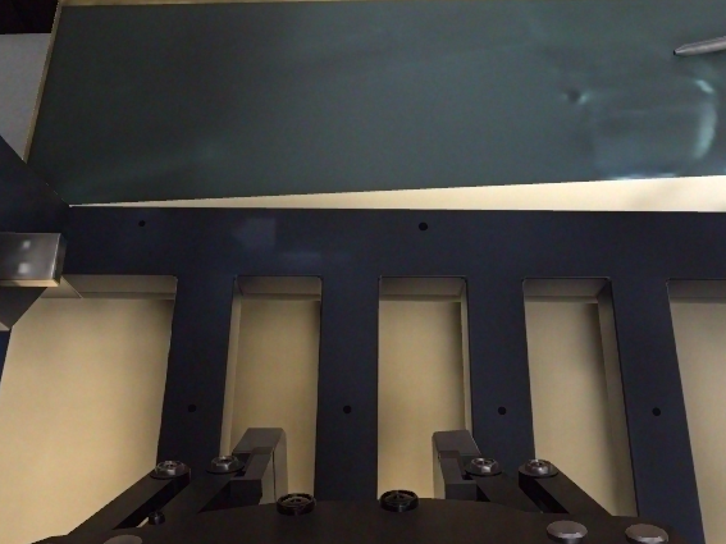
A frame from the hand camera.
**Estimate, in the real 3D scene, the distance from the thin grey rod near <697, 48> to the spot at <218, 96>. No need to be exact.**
approx 17 centimeters

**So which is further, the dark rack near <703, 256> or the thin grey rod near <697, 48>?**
The thin grey rod is farther.

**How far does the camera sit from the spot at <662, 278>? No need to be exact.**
22 centimeters, roughly.

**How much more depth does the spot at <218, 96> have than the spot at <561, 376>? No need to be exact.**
That's about 5 centimeters.

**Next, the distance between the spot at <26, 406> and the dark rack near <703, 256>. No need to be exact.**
I get 20 centimeters.

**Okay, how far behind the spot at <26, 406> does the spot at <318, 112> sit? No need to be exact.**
That's about 5 centimeters.

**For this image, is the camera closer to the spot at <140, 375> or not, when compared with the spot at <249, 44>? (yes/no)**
yes

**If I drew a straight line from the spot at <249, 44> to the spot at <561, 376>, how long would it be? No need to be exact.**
Estimated: 17 centimeters.

